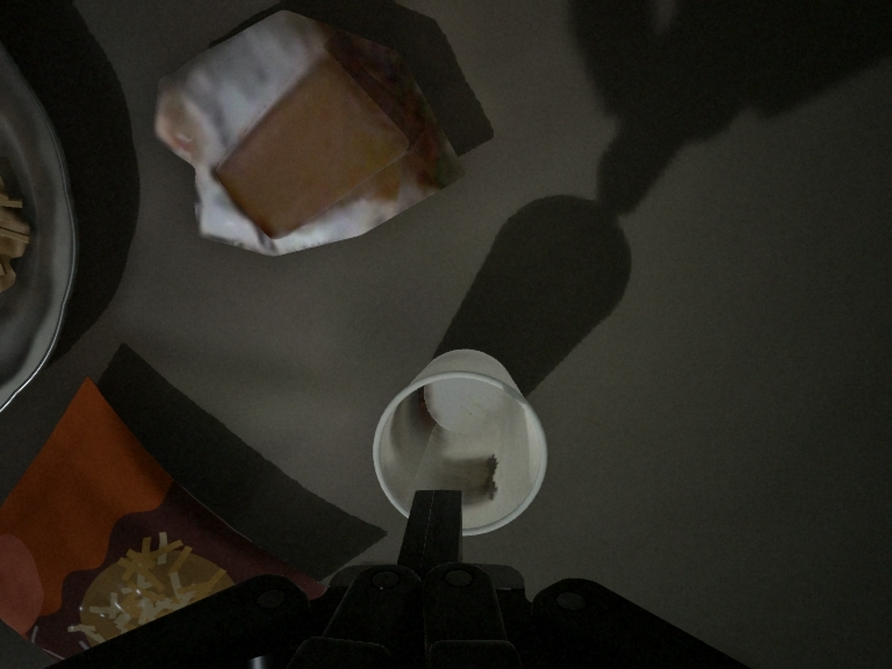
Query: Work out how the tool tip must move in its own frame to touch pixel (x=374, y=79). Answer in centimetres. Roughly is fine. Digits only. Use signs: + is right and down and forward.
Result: -3, -12, 8
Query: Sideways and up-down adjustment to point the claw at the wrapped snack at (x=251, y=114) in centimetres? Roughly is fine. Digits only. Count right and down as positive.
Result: -7, -11
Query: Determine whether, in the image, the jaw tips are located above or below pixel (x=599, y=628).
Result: above
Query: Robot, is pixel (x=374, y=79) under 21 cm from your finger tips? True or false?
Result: true
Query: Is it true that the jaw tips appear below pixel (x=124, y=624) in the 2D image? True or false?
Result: false
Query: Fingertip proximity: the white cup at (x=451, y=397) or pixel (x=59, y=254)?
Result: white cup at (x=451, y=397)
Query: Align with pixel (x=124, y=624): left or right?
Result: left
